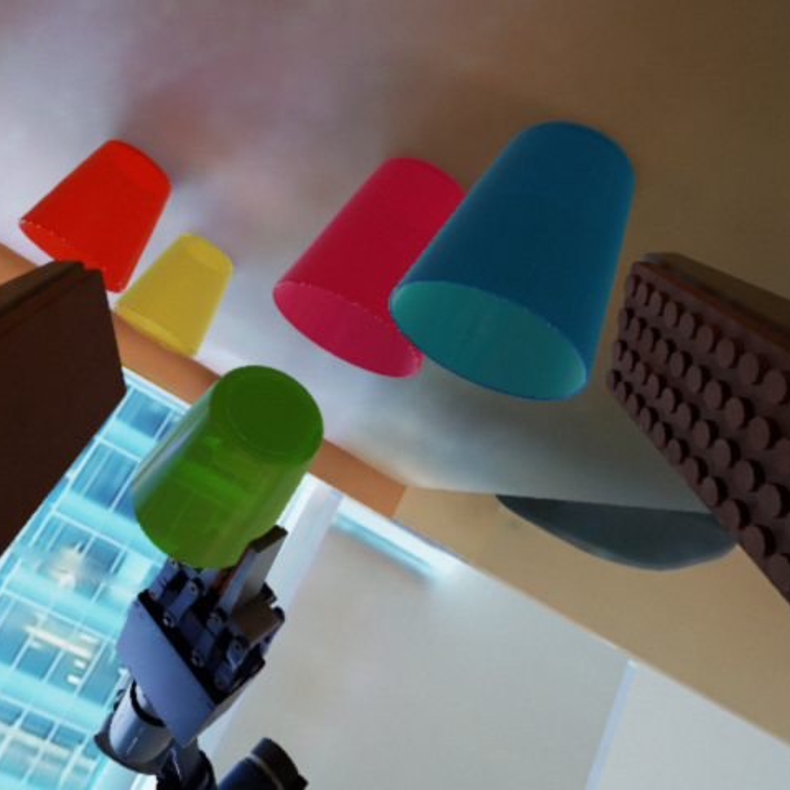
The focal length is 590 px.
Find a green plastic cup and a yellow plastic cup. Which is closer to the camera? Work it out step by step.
Green plastic cup: pixel (183, 491), depth: about 26.0 cm
Yellow plastic cup: pixel (186, 272), depth: about 47.7 cm
Depths: 26.0 < 47.7
Closer: green plastic cup
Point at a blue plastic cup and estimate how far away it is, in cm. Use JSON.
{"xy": [484, 288], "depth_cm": 18.3}
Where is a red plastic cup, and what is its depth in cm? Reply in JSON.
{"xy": [134, 190], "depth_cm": 39.8}
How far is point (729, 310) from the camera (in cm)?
6.3
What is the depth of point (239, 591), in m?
0.301
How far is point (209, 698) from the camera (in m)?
0.338
